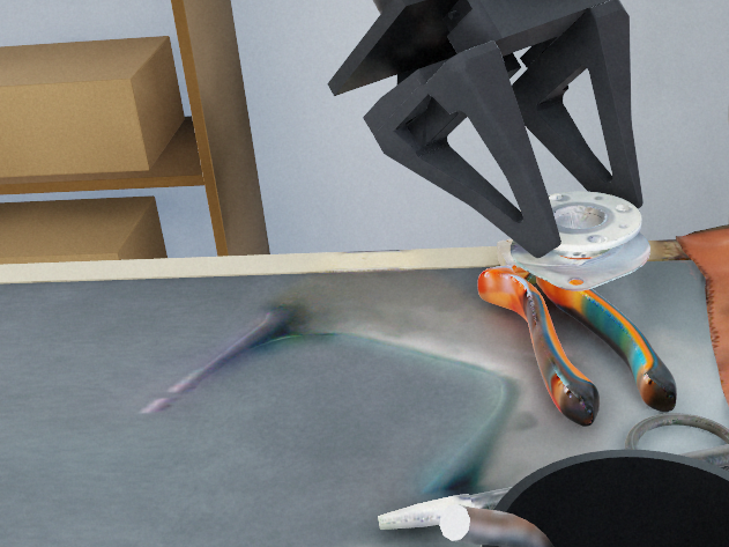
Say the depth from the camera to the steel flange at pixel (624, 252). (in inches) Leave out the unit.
15.5
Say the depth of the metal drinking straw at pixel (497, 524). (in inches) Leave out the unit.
7.0
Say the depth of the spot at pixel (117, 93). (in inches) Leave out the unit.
74.0
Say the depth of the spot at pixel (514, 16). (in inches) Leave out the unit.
14.9
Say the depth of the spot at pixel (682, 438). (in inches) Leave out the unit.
17.2
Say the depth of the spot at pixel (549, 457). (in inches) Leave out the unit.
17.1
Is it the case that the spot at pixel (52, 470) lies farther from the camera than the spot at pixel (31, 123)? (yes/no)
No
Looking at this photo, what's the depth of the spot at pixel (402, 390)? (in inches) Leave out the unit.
19.1
